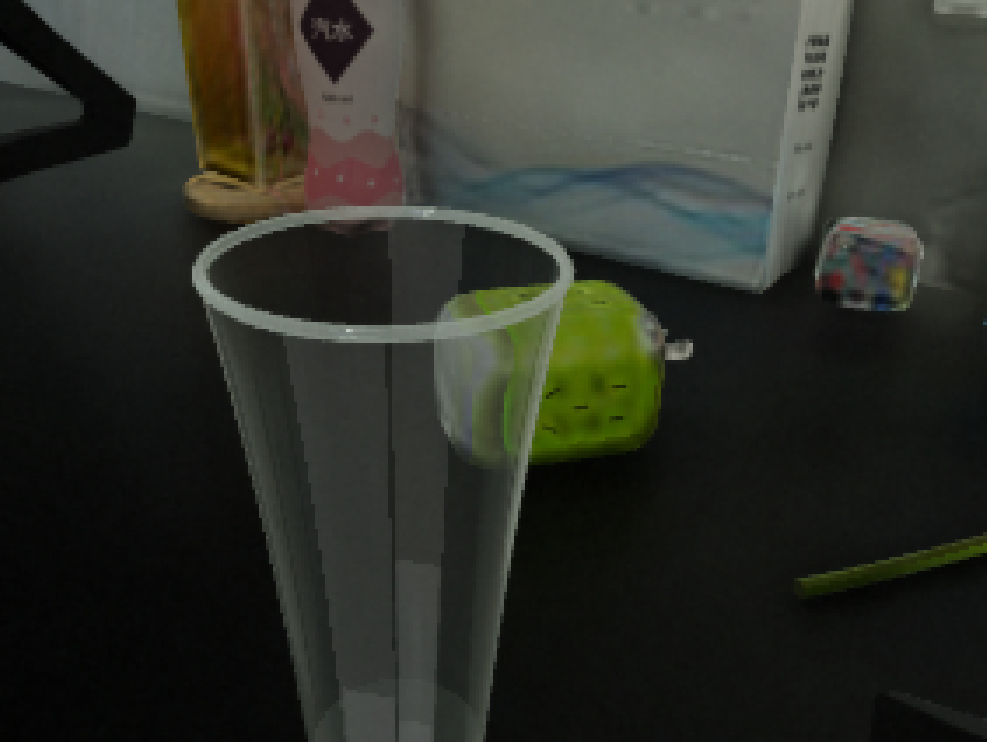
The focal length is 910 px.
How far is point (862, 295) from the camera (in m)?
0.48
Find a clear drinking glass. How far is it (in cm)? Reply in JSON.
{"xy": [390, 425], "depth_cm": 10.2}
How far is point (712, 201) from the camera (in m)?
0.49
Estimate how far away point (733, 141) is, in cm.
47.3
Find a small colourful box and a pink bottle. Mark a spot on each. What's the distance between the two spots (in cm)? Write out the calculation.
Small colourful box: pixel (880, 264), depth ≈ 46.9 cm
Pink bottle: pixel (344, 12), depth ≈ 50.5 cm
Difference across the image ≈ 31.8 cm
Depth difference = 50.5 − 46.9 = 3.6 cm
Total distance = √(difference across the image² + depth difference²) = √(31.8² + 3.6²) = 32.0 cm
